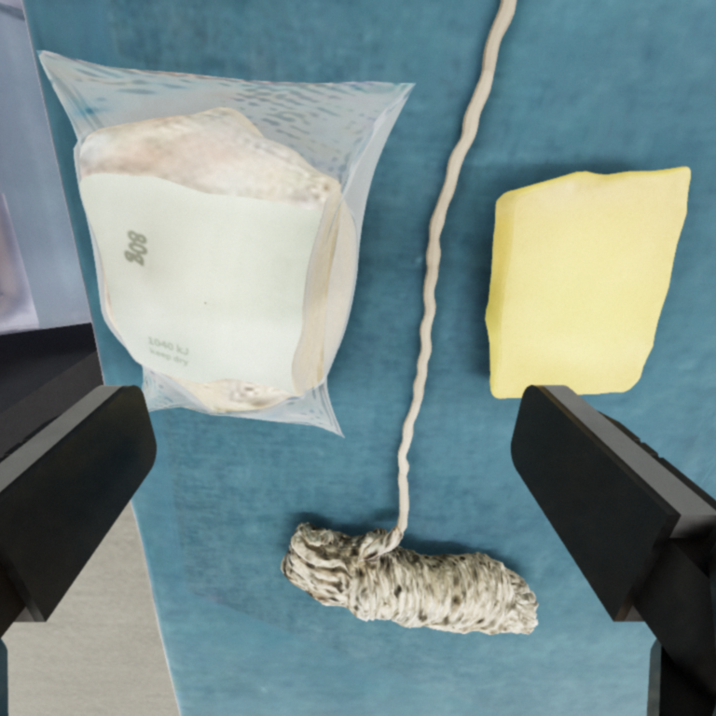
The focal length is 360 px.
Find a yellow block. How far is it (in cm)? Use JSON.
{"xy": [559, 233], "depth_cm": 13.5}
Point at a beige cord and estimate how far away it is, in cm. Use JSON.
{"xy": [407, 429], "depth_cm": 20.1}
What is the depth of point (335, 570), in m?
0.217
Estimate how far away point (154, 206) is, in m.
0.110
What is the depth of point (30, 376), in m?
0.354
